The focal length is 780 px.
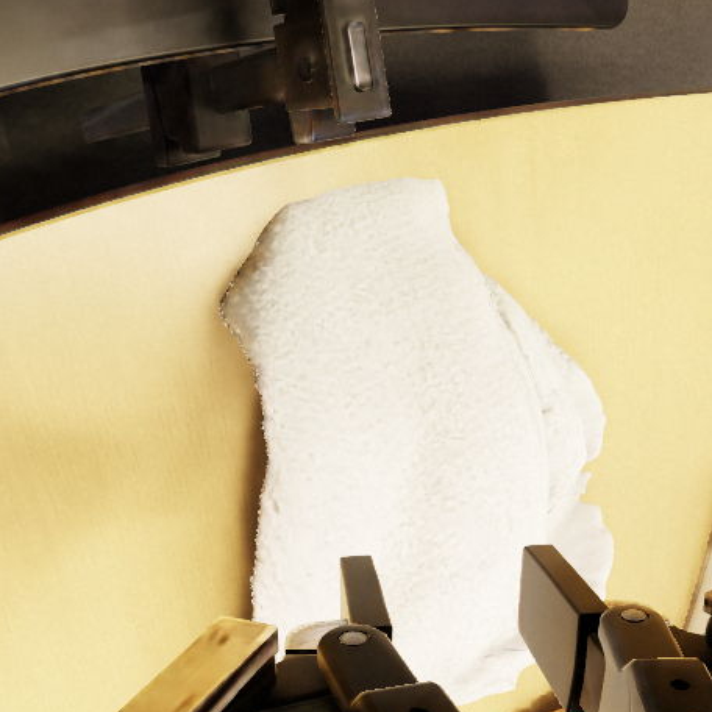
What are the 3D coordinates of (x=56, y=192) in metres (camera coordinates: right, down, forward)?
(-0.359, -0.206, 0.888)

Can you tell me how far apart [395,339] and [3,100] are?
777 mm

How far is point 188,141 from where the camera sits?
0.25 meters

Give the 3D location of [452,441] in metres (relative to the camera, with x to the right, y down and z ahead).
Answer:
(0.032, 0.028, 0.255)

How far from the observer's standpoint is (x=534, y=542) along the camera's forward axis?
27.7cm

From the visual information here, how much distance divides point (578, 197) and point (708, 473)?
0.740 feet

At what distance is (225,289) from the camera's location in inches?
9.45

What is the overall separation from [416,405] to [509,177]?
0.353 feet

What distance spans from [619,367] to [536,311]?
0.07 m

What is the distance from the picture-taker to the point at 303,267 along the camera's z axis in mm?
239

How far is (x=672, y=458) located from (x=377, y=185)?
26.0cm

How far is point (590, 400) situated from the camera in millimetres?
324

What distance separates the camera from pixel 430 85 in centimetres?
117.4

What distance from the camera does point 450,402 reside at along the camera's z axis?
10.07 inches

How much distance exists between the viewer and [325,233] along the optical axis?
0.809ft

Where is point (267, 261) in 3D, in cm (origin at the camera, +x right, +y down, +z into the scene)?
(-2.7, -2.9, 23.5)

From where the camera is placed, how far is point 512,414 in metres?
0.27
